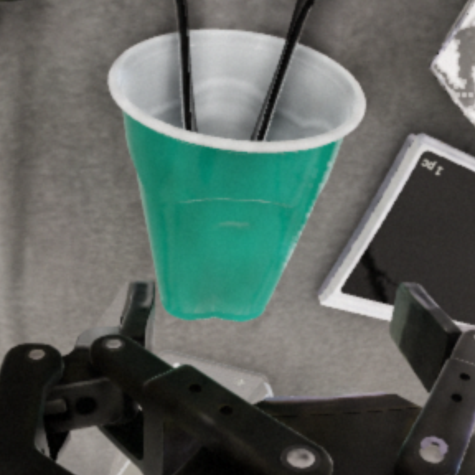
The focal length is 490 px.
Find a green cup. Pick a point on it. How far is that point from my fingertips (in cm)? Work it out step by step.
Where the fingertips would meet: at (274, 292), depth ≈ 17.5 cm
Green cup: at (228, 213), depth ≈ 17.4 cm
Ahead = object depth - fingertip depth = 17.4 - 17.5 = -0.1 cm
Right of the fingertips ≈ -1.7 cm
Down from the fingertips ≈ -2.9 cm
Distance = √(ahead² + right² + down²) = √((-0.1)² + (-1.7)² + (-2.9)²) = 3.4 cm
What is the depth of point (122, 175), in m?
0.258
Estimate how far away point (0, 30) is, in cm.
20.8
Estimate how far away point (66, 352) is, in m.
0.336
